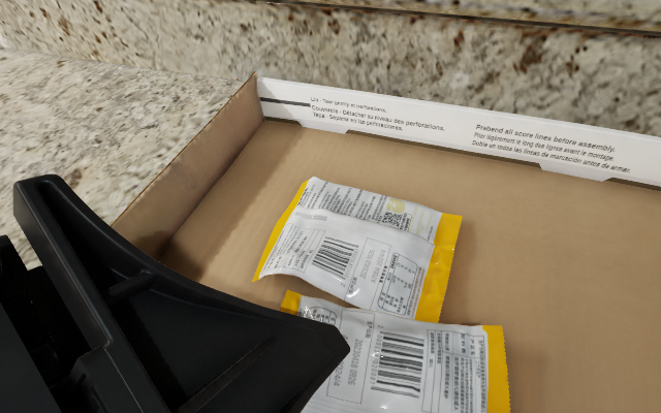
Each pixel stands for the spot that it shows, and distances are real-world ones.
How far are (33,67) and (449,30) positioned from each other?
442 mm

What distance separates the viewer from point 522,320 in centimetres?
21.1

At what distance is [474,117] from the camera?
27.9cm

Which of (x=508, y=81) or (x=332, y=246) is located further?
(x=508, y=81)

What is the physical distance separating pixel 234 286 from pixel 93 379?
14.0 cm

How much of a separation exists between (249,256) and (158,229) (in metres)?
0.059

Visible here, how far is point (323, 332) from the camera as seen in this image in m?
0.157

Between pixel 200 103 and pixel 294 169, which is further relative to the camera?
pixel 200 103

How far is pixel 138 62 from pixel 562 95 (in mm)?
410

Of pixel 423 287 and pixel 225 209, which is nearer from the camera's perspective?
pixel 423 287

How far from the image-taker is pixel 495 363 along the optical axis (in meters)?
0.181

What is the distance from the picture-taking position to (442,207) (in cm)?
27.0

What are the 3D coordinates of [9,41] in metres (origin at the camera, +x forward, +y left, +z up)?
(0.461, 0.376, 0.193)

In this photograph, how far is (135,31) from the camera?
395 mm

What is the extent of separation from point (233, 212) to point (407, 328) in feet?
0.476

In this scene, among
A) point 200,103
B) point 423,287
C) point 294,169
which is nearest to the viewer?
point 423,287

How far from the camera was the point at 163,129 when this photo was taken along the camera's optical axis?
34.7 centimetres

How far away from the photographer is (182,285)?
0.122m

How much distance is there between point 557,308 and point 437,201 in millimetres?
96

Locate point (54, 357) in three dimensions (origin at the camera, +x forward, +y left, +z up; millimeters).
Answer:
(104, 73, -40)

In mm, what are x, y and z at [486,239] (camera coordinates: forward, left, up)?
(249, -99, -21)

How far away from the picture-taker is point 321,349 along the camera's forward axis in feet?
0.499

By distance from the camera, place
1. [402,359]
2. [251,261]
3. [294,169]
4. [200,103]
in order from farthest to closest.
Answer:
[200,103] > [294,169] > [251,261] > [402,359]
